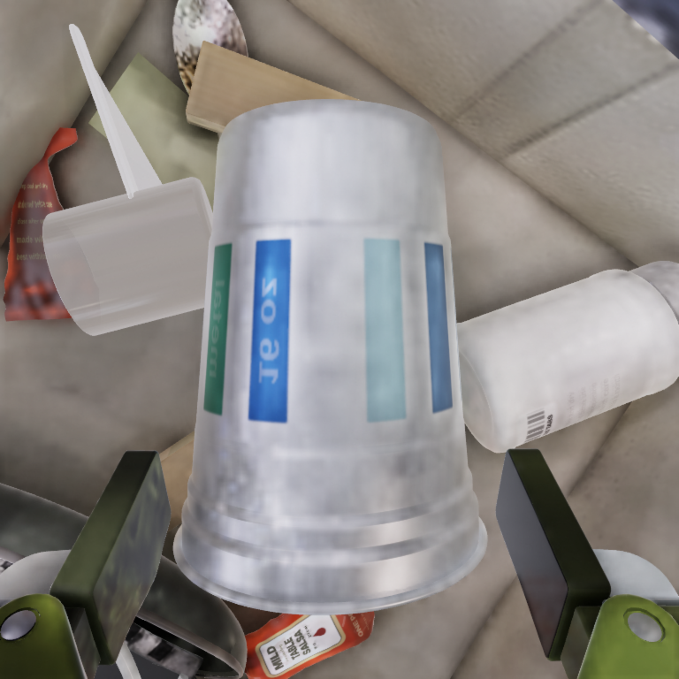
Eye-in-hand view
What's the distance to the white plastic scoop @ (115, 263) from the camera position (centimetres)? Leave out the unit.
16.4
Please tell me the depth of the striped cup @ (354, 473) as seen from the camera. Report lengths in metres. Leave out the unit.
0.129
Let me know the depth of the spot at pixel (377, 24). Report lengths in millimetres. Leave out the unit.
186
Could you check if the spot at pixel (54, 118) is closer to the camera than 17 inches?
yes
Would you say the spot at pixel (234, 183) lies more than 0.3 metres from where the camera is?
no
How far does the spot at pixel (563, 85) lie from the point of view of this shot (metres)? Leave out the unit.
0.165
